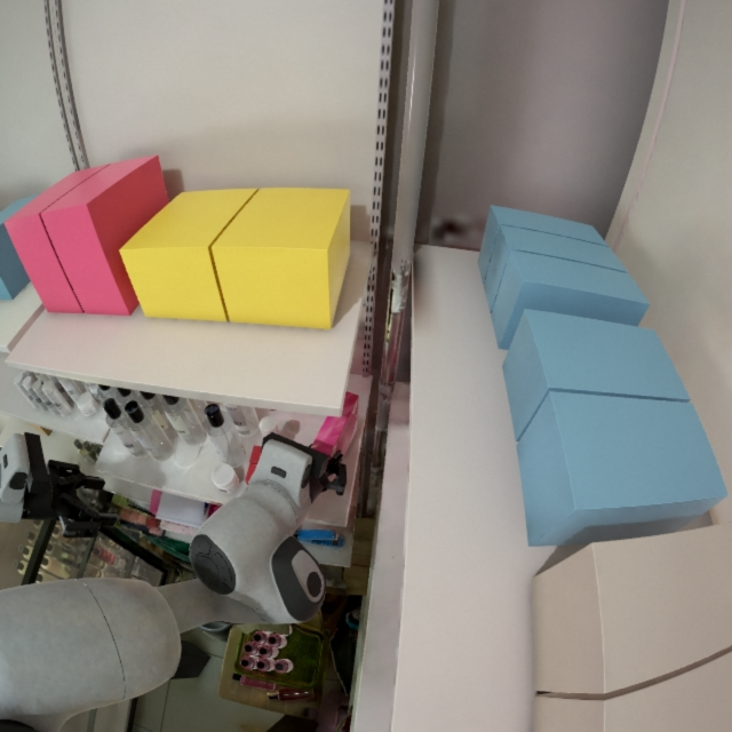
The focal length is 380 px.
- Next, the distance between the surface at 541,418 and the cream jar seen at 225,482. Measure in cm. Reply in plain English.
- About 55.1 cm.
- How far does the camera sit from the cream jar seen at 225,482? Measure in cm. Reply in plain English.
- Maybe 63.4 cm.
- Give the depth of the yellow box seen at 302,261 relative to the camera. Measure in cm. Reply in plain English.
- Close to 39.6 cm.
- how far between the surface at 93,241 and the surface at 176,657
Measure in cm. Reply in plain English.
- Straight line: 47.7 cm.
